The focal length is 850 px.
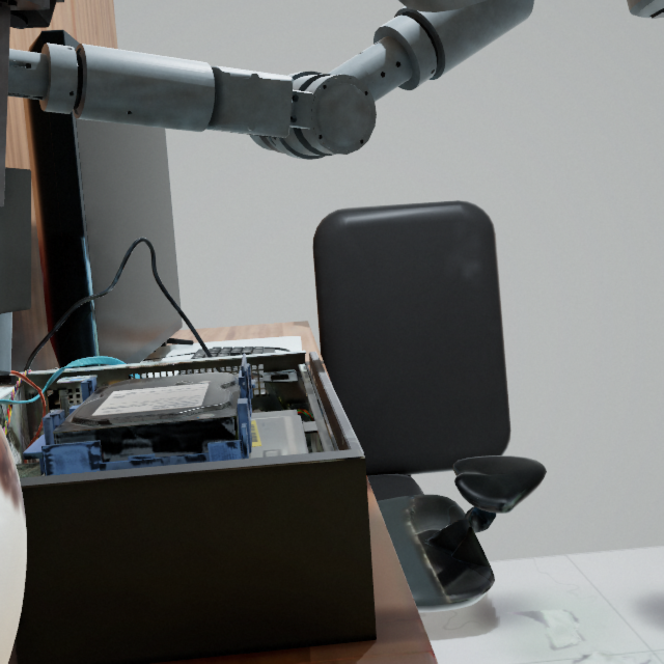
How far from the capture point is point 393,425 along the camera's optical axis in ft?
6.06

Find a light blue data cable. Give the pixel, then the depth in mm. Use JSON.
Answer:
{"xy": [104, 361], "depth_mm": 837}

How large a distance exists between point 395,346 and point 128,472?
4.687 feet

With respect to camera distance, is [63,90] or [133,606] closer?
[133,606]

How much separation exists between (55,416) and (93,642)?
0.12 m

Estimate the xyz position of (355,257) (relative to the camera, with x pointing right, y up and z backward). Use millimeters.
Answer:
(51, 162, -1850)

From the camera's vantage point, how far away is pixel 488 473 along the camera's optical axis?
4.595ft

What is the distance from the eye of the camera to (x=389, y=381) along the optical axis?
1849mm

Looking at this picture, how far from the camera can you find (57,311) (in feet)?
3.30

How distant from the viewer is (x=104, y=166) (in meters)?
1.11

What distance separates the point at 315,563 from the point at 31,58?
1.298ft

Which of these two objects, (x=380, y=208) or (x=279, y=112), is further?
(x=380, y=208)

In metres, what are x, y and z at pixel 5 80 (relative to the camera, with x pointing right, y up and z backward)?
(-0.150, 0.115, -0.388)

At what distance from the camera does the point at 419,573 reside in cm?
132.7

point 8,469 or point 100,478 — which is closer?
point 8,469

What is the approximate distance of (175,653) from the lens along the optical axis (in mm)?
450

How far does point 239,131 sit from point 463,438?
1.30 m

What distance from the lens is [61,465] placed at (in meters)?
0.47
